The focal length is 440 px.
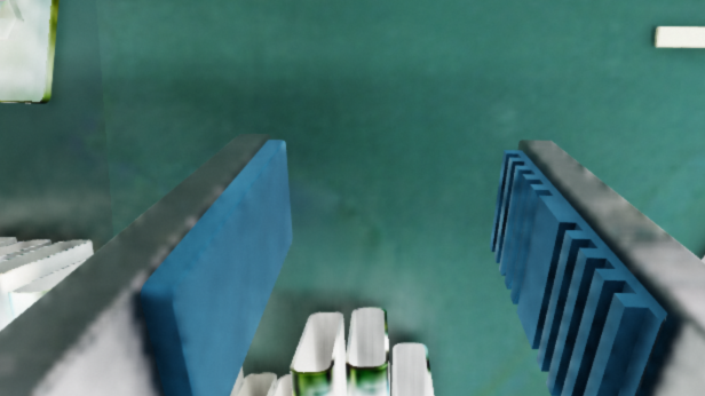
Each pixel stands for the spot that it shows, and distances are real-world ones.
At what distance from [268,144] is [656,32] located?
13.3 centimetres

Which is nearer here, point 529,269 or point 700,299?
point 700,299

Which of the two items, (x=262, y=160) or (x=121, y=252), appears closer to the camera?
(x=121, y=252)

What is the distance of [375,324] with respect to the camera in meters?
0.154

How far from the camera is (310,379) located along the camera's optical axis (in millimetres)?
115

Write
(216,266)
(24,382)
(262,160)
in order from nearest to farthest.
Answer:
1. (24,382)
2. (216,266)
3. (262,160)

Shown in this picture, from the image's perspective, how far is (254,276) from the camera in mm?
63

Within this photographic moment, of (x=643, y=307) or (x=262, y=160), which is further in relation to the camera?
(x=262, y=160)

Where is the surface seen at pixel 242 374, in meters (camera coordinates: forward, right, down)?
(0.156, -0.039, 0.063)

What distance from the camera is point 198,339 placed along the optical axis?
0.044 meters

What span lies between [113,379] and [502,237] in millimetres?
63

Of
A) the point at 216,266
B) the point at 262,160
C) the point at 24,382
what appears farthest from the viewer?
the point at 262,160

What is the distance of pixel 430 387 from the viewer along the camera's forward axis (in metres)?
0.125

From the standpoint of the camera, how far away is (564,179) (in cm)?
6.0

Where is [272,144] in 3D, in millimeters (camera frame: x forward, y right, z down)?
(77, -14, -9)

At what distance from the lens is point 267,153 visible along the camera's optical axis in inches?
2.87

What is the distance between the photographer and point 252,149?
0.239ft

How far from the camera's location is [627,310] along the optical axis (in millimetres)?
37

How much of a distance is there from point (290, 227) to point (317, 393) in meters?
0.055

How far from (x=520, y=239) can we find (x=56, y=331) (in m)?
0.060

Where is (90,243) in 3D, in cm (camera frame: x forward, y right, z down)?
(15.4, -9.0, 1.6)
